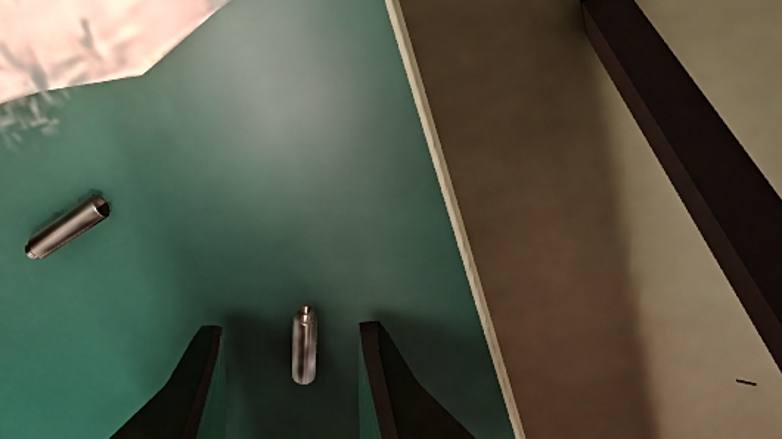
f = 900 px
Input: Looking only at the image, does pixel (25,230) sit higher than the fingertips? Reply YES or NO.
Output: YES.
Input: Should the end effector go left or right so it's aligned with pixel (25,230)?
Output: My answer: left.
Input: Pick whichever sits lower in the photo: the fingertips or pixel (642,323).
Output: The fingertips are lower in the photo.
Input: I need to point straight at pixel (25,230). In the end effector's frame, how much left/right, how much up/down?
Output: Move the gripper 58 mm left and 33 mm up.
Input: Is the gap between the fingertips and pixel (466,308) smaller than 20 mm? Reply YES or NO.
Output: NO
